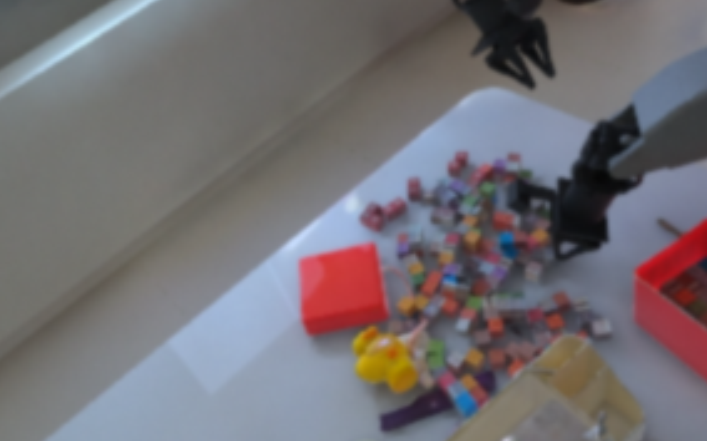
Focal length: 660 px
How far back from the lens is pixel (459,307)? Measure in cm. 101.0
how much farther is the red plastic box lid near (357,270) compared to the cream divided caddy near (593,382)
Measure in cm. 25.2
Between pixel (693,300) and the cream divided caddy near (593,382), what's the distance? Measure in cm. 19.5
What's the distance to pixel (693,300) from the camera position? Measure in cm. 89.4
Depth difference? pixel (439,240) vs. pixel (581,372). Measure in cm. 23.4
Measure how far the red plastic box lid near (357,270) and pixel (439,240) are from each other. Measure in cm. 14.4
